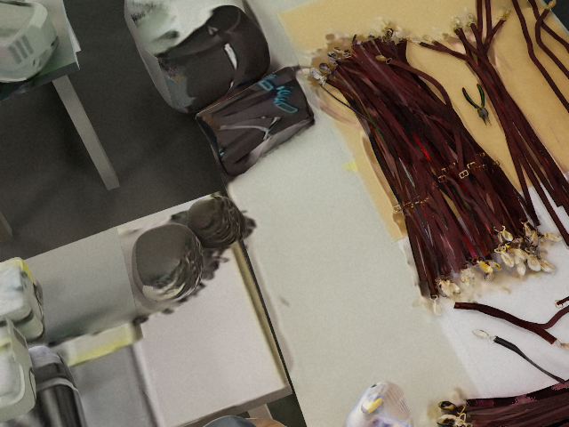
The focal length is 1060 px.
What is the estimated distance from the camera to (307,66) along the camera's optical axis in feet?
11.277

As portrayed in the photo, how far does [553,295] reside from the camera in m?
2.753

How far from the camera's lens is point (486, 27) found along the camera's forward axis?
3.385 m

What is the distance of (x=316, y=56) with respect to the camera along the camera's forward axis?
11.341 feet

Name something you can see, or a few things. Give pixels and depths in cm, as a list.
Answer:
- long maroon strap (551, 4): 337.4 cm

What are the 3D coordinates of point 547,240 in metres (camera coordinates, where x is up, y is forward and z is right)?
(-0.073, 2.859, 0.708)

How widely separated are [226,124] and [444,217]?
0.757 m

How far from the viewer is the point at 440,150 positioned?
305.6 cm

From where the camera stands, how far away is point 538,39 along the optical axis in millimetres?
3286

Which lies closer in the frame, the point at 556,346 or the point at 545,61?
the point at 556,346

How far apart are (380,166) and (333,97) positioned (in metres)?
0.308

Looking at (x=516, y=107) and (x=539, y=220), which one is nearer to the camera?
(x=539, y=220)

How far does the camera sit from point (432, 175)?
301.7 centimetres

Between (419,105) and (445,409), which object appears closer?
(445,409)

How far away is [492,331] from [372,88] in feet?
3.010

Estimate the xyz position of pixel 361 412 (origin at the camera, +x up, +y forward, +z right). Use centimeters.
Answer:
(-44.9, 239.7, 17.4)

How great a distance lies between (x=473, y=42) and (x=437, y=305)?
992mm

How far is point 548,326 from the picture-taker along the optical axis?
2694 mm
